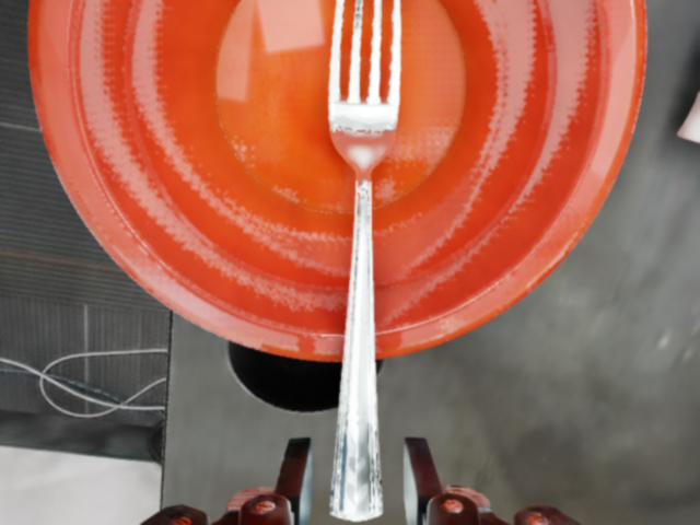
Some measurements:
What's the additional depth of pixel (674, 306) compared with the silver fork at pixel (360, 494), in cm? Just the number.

7.1

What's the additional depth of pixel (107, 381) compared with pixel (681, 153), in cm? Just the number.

92.4

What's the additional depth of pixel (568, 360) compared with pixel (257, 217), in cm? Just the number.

5.1

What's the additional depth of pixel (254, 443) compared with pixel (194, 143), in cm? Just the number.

7.7

